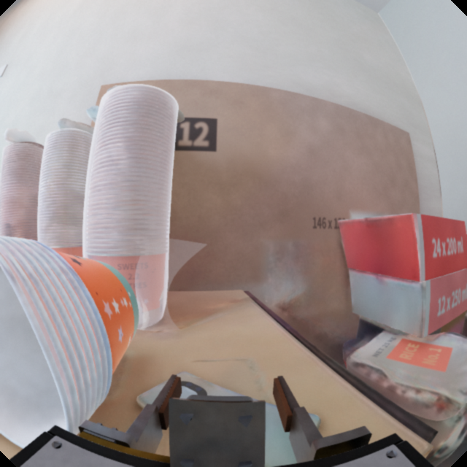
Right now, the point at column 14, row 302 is 24.4 centimetres from the gripper tips.
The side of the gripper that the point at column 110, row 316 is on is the left.
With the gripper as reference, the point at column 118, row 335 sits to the left.
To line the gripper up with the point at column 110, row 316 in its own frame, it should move 9.8 centimetres left and 4.6 centimetres up.
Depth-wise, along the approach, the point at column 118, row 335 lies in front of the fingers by 2.4 centimetres.
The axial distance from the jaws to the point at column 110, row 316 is 1.6 centimetres.
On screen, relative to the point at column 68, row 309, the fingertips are lower.
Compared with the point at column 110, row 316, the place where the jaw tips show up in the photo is lower.
